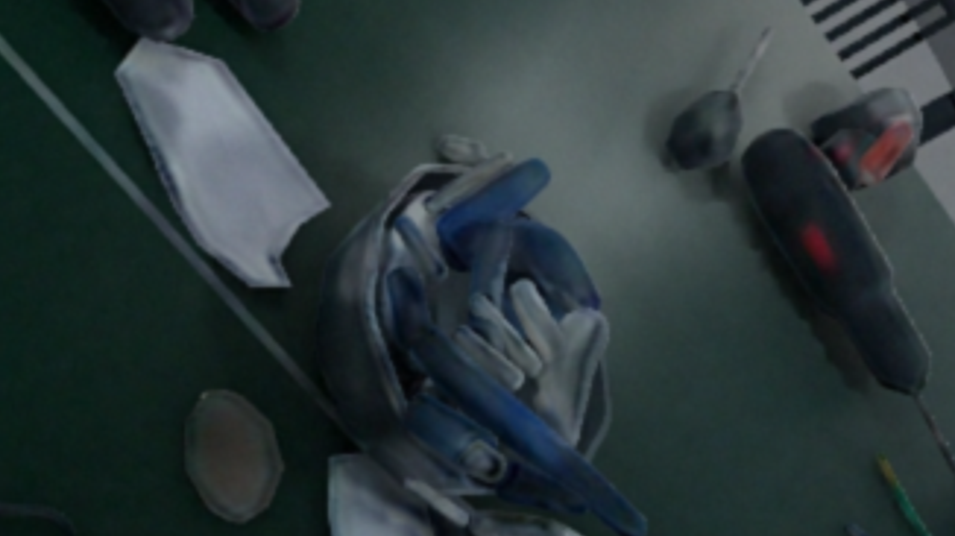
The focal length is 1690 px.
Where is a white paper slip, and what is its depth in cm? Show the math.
Position in the image: (270, 188)
Endpoints: (131, 50), (284, 250)
Apparent size = sqrt((284 - 131)**2 + (250 - 50)**2) = 252 px
Real size ~ 10.3 cm
Distance from the camera = focal length * real size / apparent size = 1690 * 10.3 / 252 = 69.1 cm
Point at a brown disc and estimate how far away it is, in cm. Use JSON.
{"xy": [227, 437], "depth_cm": 63.6}
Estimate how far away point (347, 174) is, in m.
0.753
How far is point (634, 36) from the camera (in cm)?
100.9
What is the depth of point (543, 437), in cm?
67.4
